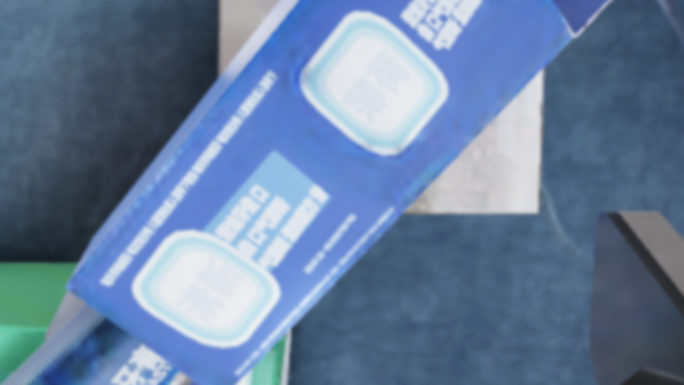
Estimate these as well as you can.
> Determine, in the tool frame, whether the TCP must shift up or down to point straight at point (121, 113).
down
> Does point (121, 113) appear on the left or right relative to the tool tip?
left
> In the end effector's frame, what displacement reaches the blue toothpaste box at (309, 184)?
right by 0.8 cm, then down by 5.0 cm, then forward by 18.7 cm
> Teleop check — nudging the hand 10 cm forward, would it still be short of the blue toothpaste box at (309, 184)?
yes
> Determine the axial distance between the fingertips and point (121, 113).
29.0 cm
